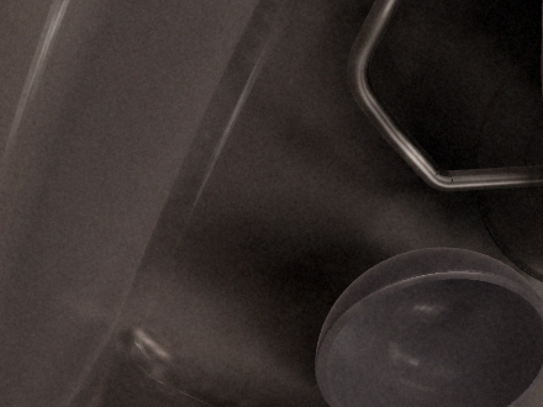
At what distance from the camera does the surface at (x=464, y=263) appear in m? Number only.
0.083

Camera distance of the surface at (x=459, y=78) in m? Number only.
0.104

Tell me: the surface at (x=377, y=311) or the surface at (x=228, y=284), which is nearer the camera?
surface at (x=377, y=311)

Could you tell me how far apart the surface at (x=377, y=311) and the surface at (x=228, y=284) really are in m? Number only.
0.037

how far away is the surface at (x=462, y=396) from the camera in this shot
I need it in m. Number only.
0.103

